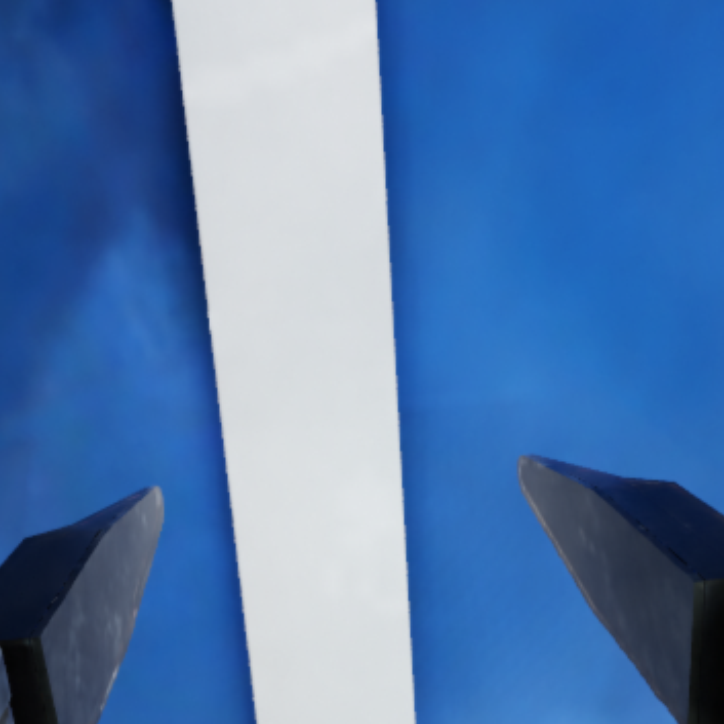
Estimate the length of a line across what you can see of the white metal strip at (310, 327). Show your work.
Actual span ≈ 4.6 cm
Edge pixels: (211, 340), (393, 318)
Span in the image = √((393 - 211)² + (340 - 318)²) = 183 px
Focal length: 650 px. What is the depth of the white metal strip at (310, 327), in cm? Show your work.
Depth = focal length · actual span / span in the image = 650 · 4.6 / 183 = 16.3 cm
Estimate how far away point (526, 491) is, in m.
0.128
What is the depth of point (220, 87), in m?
0.150
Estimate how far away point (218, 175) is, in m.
0.155
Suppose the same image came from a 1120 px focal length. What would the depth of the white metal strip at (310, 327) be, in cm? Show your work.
Depth = focal length · actual span / span in the image = 1120 · 4.6 / 183 = 28.2 cm
